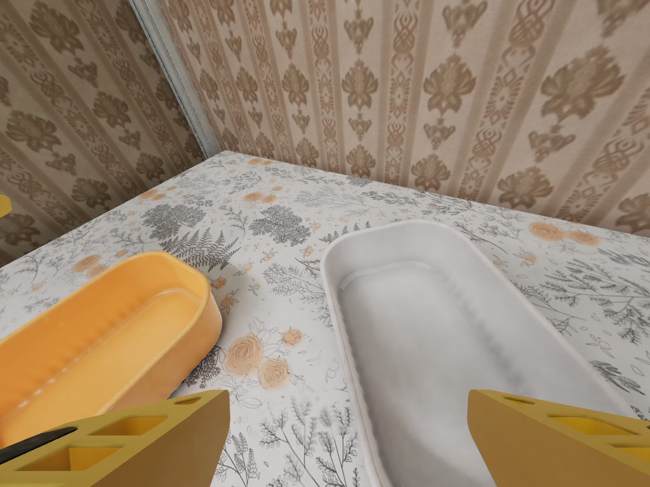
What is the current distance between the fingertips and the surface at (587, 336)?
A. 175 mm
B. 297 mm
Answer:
B. 297 mm
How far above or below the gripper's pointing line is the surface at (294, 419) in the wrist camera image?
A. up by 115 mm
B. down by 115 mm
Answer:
B. down by 115 mm
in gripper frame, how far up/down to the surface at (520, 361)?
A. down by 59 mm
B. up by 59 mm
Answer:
A. down by 59 mm
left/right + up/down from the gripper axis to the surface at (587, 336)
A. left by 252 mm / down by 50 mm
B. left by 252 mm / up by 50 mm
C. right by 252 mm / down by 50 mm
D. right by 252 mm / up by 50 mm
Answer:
C. right by 252 mm / down by 50 mm
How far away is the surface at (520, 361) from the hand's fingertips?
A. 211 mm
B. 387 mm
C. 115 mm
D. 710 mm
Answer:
A. 211 mm
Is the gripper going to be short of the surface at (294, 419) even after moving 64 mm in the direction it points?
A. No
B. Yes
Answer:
B. Yes
